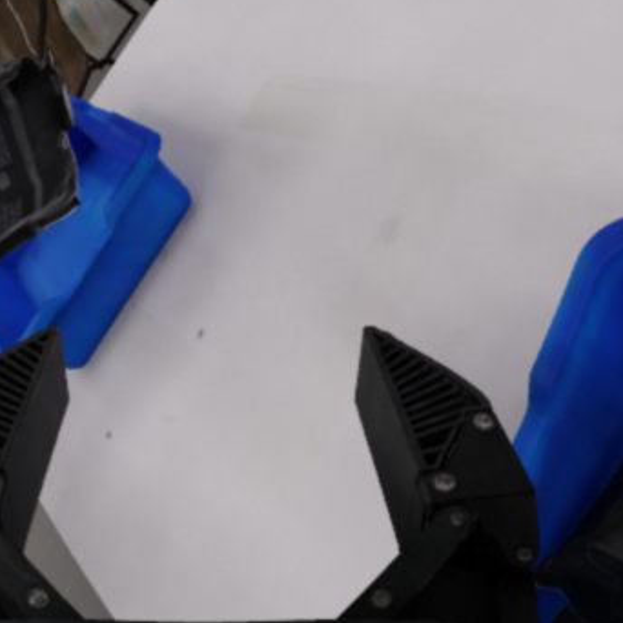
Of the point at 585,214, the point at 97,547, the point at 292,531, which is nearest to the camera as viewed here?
the point at 585,214

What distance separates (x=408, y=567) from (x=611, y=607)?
17.5cm

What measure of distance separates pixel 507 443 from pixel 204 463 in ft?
1.056

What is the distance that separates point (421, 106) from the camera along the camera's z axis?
1.478ft

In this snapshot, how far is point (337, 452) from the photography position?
0.381 metres

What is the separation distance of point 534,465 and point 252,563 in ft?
0.671

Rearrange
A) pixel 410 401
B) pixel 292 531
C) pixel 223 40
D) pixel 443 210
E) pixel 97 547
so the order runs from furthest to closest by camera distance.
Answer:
pixel 223 40 > pixel 97 547 > pixel 443 210 > pixel 292 531 > pixel 410 401

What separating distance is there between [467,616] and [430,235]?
1.000 ft

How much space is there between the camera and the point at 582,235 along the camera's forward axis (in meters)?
0.339

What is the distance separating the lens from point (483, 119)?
411 mm

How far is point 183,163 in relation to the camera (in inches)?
24.21

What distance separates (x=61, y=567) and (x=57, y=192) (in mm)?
1556

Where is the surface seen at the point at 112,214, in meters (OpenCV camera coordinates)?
(-0.154, -0.075, 0.500)

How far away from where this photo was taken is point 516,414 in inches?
12.81

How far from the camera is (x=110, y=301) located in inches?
21.82

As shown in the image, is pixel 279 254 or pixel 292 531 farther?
pixel 279 254

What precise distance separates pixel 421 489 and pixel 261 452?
28.7 cm

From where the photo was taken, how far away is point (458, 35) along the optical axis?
1.491 ft

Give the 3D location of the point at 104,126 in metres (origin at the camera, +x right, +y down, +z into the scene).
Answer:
(-0.200, -0.179, 0.613)

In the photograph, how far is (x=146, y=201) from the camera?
0.532 m

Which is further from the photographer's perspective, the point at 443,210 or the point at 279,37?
the point at 279,37

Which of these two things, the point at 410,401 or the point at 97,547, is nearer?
the point at 410,401

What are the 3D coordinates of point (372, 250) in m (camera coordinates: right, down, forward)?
(0.039, -0.038, 0.428)
